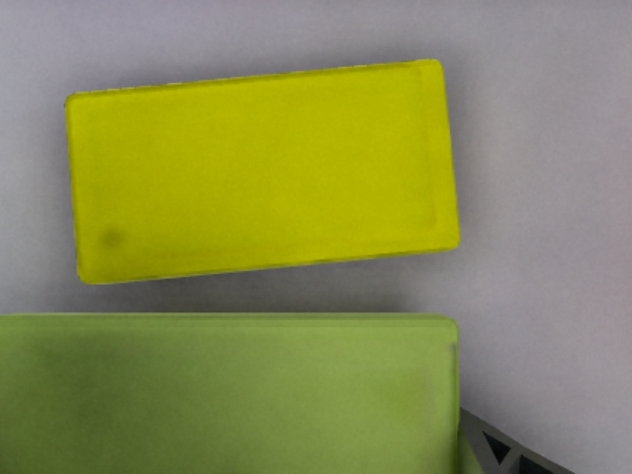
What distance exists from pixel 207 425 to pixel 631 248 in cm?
7.9

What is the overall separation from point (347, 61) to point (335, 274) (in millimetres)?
36

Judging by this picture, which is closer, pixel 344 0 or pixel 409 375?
pixel 409 375

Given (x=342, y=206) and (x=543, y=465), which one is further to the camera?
(x=342, y=206)

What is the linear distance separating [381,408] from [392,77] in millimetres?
54

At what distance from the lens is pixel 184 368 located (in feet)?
0.38

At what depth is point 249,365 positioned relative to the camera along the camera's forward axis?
0.11 m

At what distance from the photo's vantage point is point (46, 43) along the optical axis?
0.509ft

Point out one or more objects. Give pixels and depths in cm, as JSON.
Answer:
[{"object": "yellow block", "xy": [241, 187], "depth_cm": 14.0}]

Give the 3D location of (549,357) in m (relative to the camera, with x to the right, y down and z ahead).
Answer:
(0.039, 0.020, 0.149)

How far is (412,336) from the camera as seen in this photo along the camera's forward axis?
114 mm

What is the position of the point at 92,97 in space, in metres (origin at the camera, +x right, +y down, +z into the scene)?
(-0.035, -0.022, 0.142)

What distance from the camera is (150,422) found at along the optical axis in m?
0.11

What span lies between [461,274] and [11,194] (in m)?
0.08

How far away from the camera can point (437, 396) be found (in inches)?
4.48

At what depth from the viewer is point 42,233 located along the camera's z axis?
15.3 centimetres

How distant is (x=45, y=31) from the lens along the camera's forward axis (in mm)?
155
